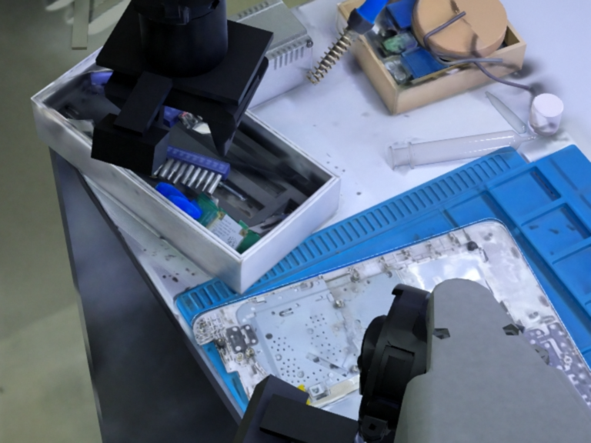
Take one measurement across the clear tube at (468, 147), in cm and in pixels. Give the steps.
Real span ≈ 10.4 cm
Opposite edges: (388, 157), (521, 142)
Apparent span = √((521 − 388)² + (157 − 142)²) = 134 px
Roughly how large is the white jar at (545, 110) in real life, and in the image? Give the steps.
Real span ≈ 3.3 cm
Opposite edges: (540, 135), (550, 93)
Apparent span = √((550 − 540)² + (135 − 93)²) = 43 px
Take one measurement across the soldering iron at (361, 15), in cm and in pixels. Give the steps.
Real span ≈ 1.9 cm
Opposite edges: (352, 10), (373, 22)
Apparent span = √((373 − 352)² + (22 − 10)²) = 24 px
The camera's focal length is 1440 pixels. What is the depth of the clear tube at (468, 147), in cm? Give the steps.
Depth = focal length × real span / apparent span = 1440 × 10.4 / 134 = 111.8 cm
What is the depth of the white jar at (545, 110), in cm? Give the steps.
Depth = focal length × real span / apparent span = 1440 × 3.3 / 43 = 110.5 cm
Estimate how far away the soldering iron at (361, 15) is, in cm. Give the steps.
Depth = focal length × real span / apparent span = 1440 × 1.9 / 24 = 114.0 cm
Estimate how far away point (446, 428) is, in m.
0.55
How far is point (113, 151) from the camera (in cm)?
91.1
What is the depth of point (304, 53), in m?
1.12
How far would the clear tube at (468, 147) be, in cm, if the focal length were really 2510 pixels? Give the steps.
Depth = focal length × real span / apparent span = 2510 × 10.4 / 134 = 194.8 cm
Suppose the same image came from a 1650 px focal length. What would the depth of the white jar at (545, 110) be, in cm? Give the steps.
Depth = focal length × real span / apparent span = 1650 × 3.3 / 43 = 126.6 cm
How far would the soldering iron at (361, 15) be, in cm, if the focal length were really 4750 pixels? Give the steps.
Depth = focal length × real span / apparent span = 4750 × 1.9 / 24 = 376.0 cm
